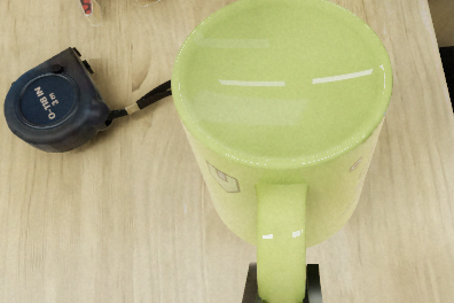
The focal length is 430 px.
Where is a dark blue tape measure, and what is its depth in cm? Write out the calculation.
Position in the image: (51, 122)
Endpoints: (60, 53), (104, 129)
Span in the image = √((104 - 60)² + (129 - 53)²) = 88 px
True span ≈ 6.3 cm
Depth = focal length · true span / span in the image = 430 · 6.3 / 88 = 30.8 cm
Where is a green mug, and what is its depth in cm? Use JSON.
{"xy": [240, 105], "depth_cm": 15.8}
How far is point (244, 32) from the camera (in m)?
0.177
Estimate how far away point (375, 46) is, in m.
0.170
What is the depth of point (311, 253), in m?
0.296
